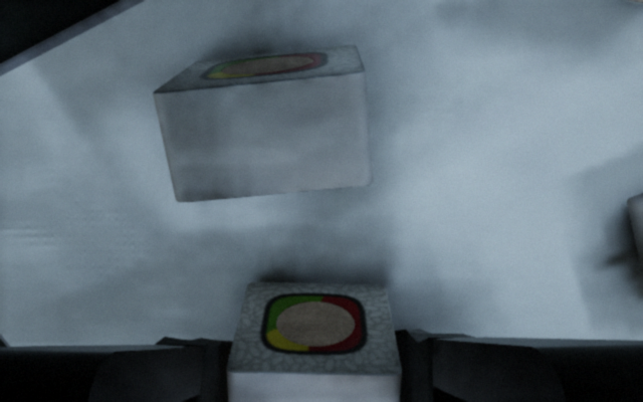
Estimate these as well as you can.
I'd like to know the width of the white sushi slice seen at (294,108). [millimeters]
Answer:
36
From this vantage point, how far off is the white sushi slice seen at (294,108)? [millimeters]
Answer:
97
